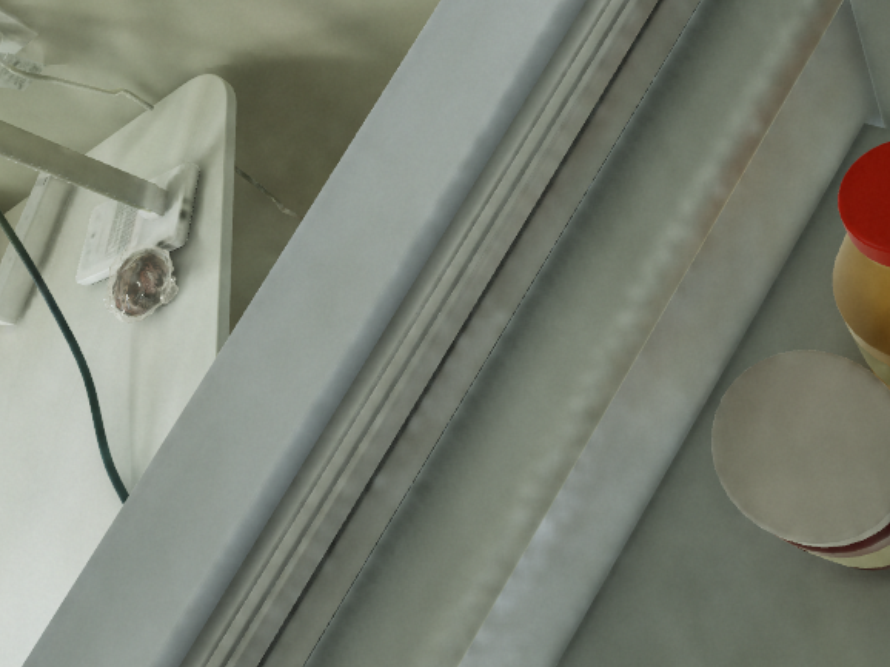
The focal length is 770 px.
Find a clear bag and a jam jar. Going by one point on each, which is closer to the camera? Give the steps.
Clear bag: pixel (134, 265), depth ≈ 77.6 cm
Jam jar: pixel (790, 461), depth ≈ 25.6 cm
Depths: 25.6 < 77.6
Closer to the camera: jam jar
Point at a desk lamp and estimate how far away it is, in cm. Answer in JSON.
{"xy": [156, 225], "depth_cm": 82.9}
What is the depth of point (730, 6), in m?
0.26
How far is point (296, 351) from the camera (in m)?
0.23
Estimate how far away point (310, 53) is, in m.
0.96
